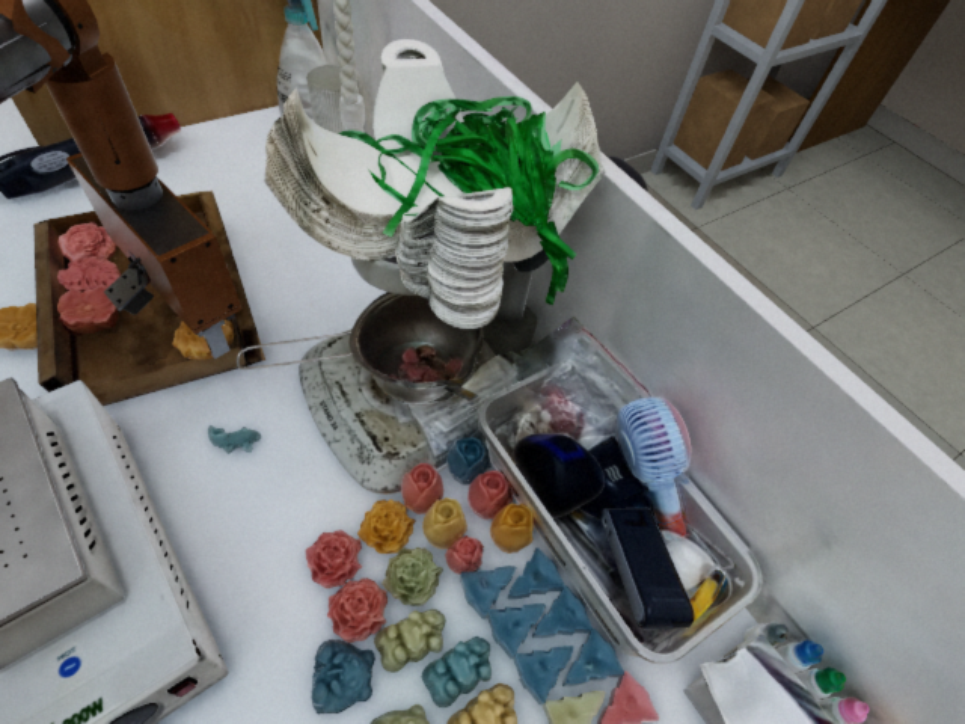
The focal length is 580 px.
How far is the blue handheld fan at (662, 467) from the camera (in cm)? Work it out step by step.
Physical size ≈ 4.8 cm
Opposite edges: (636, 478), (690, 456)
Apparent size = √((690 − 636)² + (478 − 456)²) = 58 px
Distance = focal length × physical size ÷ apparent size = 580 × 4.8 ÷ 58 = 48.0 cm
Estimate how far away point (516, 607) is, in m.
0.505
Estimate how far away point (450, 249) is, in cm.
34.3
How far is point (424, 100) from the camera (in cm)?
45.7
